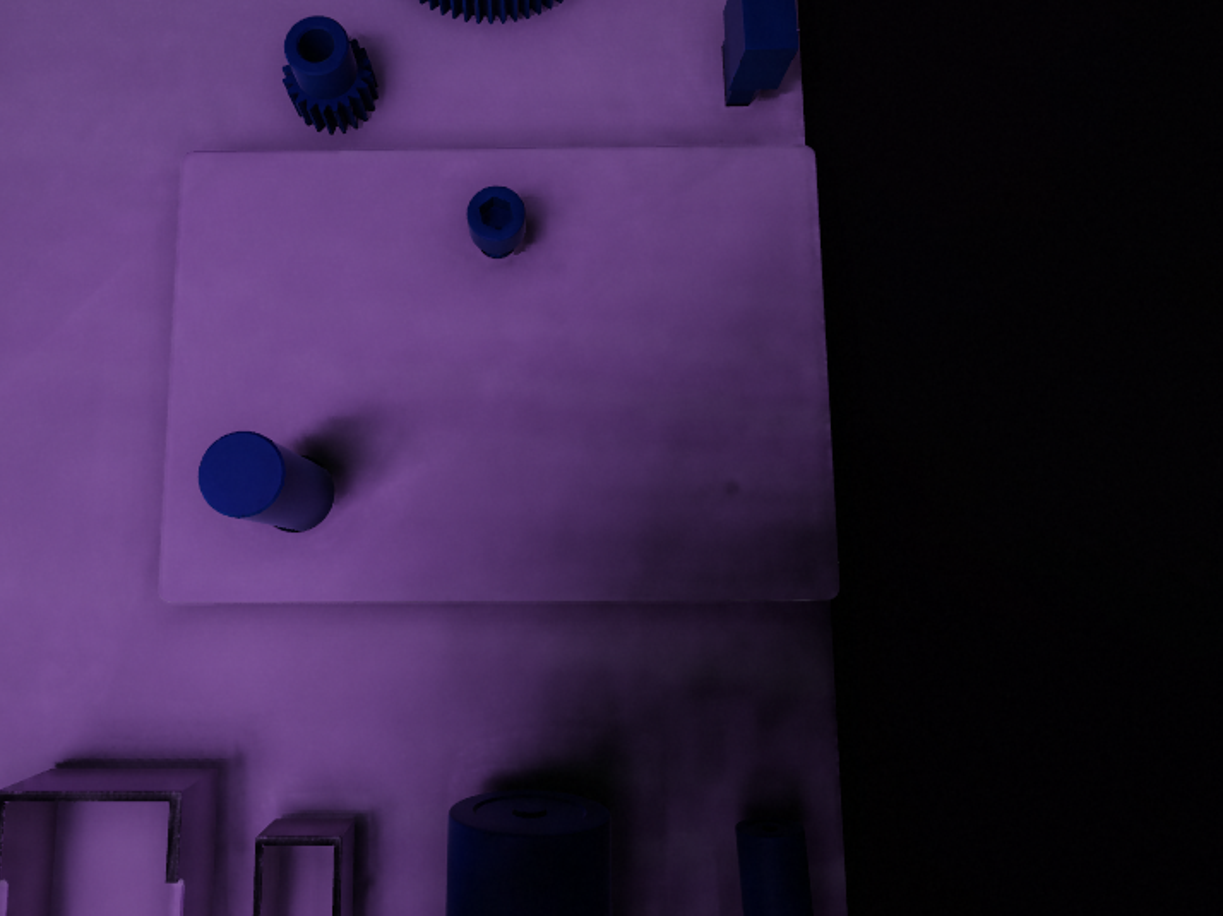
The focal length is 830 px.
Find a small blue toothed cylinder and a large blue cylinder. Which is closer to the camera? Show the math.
Small blue toothed cylinder: at (322, 74), depth ≈ 19.2 cm
Large blue cylinder: at (521, 906), depth ≈ 15.4 cm
Comparison: 15.4 < 19.2
Answer: large blue cylinder
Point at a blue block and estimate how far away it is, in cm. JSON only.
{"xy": [768, 41], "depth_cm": 18.4}
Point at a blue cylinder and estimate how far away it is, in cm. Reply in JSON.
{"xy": [266, 481], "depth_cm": 14.9}
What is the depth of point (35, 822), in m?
0.18
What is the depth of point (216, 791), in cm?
19.0
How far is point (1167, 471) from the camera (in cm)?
20.3
